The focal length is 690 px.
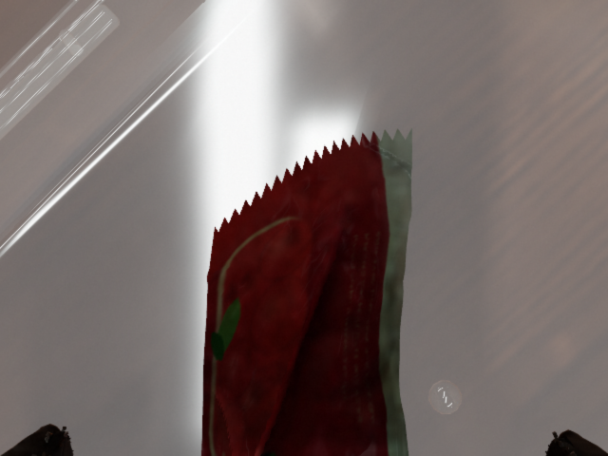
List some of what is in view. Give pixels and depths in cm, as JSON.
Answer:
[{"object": "red plastic wrapper", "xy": [293, 377], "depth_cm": 11.0}]

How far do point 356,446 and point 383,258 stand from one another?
30 mm

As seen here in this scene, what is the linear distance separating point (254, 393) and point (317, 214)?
0.03 m

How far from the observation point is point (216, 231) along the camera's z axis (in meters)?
0.11

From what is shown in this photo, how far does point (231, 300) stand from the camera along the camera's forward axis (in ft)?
0.35

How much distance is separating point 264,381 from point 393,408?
0.81 inches

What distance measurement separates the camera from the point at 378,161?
10.5cm

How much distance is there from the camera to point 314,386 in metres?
0.11

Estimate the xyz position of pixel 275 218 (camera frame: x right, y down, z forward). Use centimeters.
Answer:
(-0.4, -0.1, 10.4)

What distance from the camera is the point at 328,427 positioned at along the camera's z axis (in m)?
0.11

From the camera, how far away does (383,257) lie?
0.10 m

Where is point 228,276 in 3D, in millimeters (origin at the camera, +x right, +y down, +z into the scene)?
(-11, 7, 104)

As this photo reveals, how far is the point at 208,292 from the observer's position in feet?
0.34

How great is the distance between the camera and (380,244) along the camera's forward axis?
10.4cm
